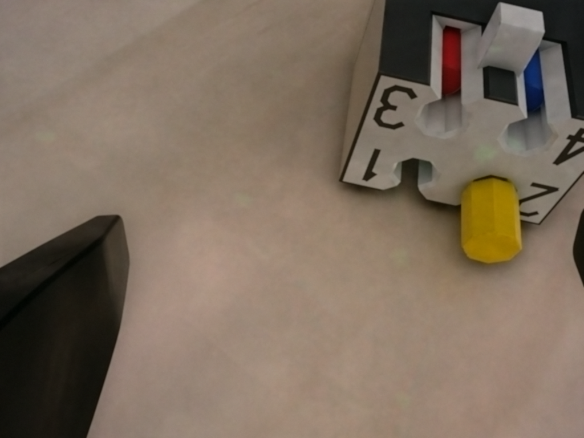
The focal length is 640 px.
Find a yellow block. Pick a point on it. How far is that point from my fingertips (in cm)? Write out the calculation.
Where the fingertips would meet: at (352, 242), depth ≈ 11.4 cm
Yellow block: at (491, 242), depth ≈ 15.4 cm
Ahead = object depth − fingertip depth = 15.4 − 11.4 = 4.0 cm
Right of the fingertips ≈ 3.7 cm
Down from the fingertips ≈ 0.1 cm
Total distance = √(ahead² + right² + down²) = √(4.0² + 3.7² + 0.1²) = 5.4 cm
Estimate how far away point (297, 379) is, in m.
0.143
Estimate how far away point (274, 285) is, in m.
0.156
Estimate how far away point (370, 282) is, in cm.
16.0
